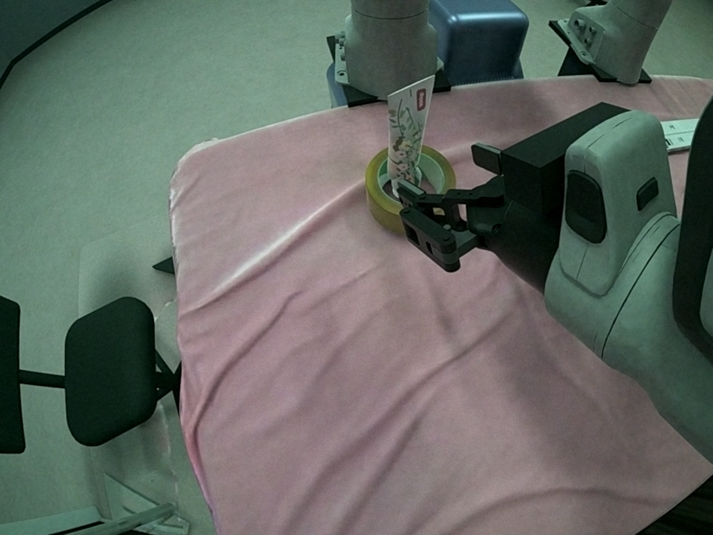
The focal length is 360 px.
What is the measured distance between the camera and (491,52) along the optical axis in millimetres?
649

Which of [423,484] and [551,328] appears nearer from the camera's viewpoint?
[423,484]

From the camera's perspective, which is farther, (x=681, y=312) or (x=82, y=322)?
(x=82, y=322)

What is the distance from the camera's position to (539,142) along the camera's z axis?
14.8 cm

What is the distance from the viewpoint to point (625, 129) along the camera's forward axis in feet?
0.384

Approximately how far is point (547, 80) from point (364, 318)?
53.4 centimetres

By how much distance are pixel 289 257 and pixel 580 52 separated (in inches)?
27.07

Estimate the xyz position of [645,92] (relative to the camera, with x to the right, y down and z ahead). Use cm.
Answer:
(60.3, -36.4, 52.1)

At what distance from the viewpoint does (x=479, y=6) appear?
0.583 meters

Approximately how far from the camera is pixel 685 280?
89 mm

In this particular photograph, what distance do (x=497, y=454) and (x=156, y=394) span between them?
27.55 inches

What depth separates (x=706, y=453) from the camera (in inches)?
3.58

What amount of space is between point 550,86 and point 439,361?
519 millimetres

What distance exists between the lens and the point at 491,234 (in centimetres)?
21.7

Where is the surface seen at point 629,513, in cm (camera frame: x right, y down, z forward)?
(34.2, 30.8, 28.6)

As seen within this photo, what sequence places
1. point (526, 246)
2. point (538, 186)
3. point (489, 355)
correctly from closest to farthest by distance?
1. point (538, 186)
2. point (526, 246)
3. point (489, 355)

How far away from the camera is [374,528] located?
0.321 metres
